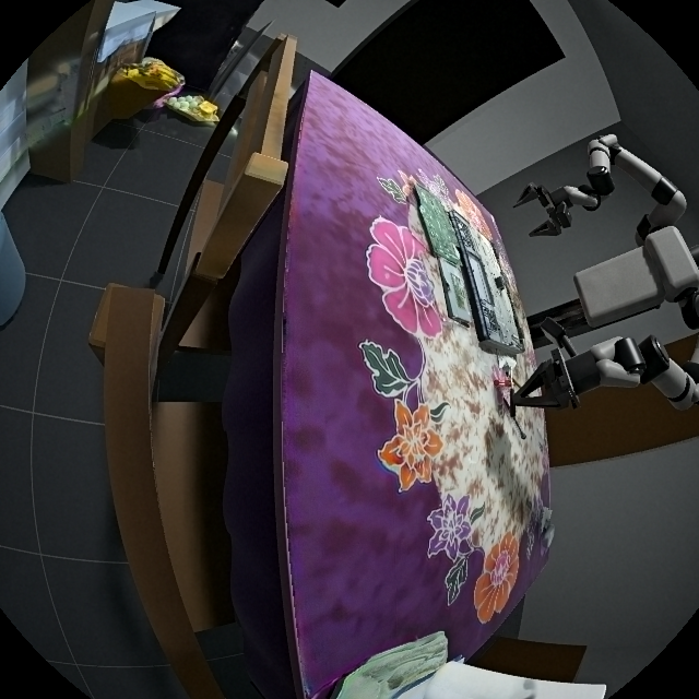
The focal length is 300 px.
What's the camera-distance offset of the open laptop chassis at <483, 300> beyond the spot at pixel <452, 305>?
From the camera, the open laptop chassis at <483, 300> is more distant than the spot at pixel <452, 305> by 0.069 m.

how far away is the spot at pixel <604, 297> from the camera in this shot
The camera sees the spot at pixel <604, 297> at a depth of 0.638 m.

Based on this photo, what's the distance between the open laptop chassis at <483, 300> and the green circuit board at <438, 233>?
As the crow flies, the open laptop chassis at <483, 300> to the green circuit board at <438, 233> is 0.151 m.

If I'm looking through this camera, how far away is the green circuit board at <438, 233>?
The green circuit board at <438, 233> is at a depth of 0.498 m.

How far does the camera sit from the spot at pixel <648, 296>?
Looking through the camera, the spot at pixel <648, 296> is about 0.526 m away.

